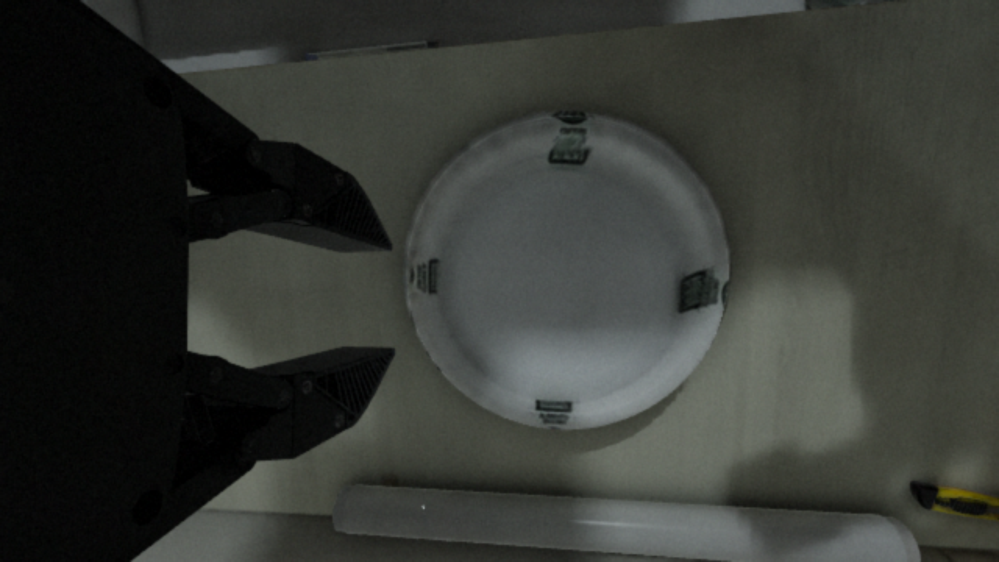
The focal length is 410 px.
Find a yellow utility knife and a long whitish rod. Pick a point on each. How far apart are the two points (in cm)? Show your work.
Yellow utility knife: pixel (987, 503), depth ~ 28.5 cm
Long whitish rod: pixel (715, 526), depth ~ 29.0 cm
Offset across the image ~ 18.7 cm
Depth offset = 29.0 - 28.5 = 0.5 cm
Total distance = sqrt(offset across the image**2 + depth offset**2) = sqrt(18.7**2 + 0.5**2) = 18.7 cm
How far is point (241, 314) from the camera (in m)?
0.34
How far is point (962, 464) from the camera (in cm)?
28.9
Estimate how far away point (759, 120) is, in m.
0.26
